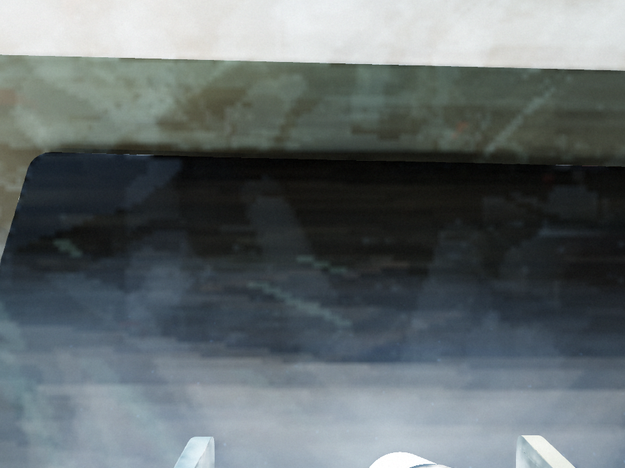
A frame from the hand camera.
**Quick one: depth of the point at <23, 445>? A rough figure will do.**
Around 26 cm

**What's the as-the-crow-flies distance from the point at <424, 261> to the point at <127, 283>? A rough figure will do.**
Around 18 cm

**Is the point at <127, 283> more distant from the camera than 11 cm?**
Yes

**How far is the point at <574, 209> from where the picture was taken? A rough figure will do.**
Around 30 cm

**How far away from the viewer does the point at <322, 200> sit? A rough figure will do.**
Around 30 cm

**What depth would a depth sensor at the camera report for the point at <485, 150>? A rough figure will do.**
Around 32 cm

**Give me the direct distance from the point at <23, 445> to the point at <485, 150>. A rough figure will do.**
Around 32 cm

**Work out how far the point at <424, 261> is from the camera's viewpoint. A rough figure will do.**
Around 29 cm

